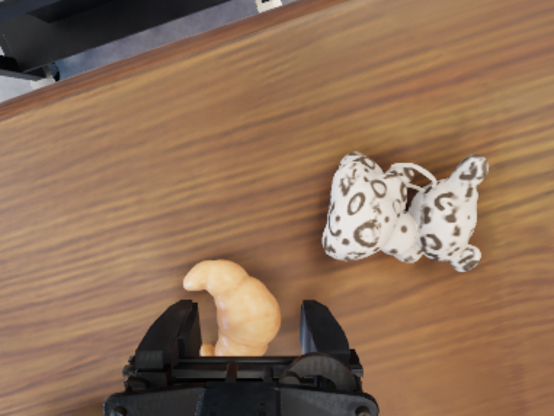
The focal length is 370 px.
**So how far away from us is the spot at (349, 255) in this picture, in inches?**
It's 6.4 in away.

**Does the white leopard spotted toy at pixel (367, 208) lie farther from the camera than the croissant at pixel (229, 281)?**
no

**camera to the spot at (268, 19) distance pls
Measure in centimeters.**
I'd say 17.7 cm.

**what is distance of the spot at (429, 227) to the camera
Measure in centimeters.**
I'd estimate 16.5 cm.

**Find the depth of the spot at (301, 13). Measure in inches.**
Around 6.9 in.

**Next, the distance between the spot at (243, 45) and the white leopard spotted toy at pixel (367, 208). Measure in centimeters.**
It's about 9.0 cm.

